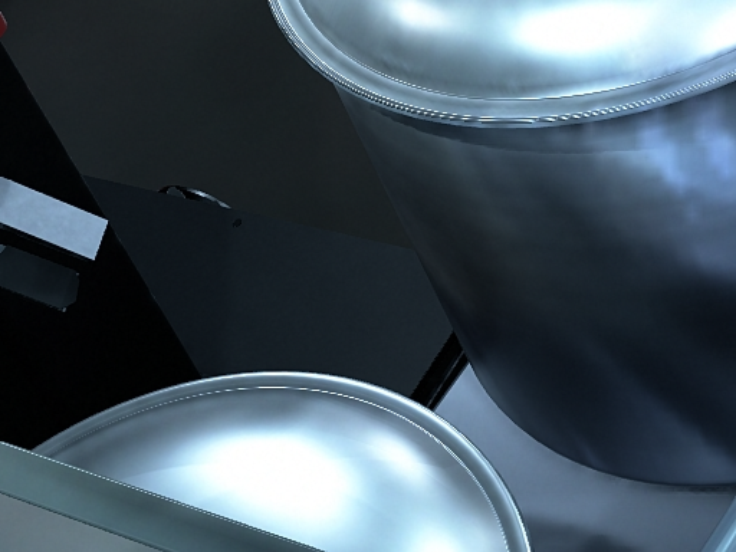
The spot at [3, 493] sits 0.64 metres from the camera.
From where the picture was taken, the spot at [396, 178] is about 1.34 metres away.
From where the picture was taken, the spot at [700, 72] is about 1.19 metres away.
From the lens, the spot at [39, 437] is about 2.20 metres away.
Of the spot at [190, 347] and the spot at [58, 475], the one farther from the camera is the spot at [190, 347].
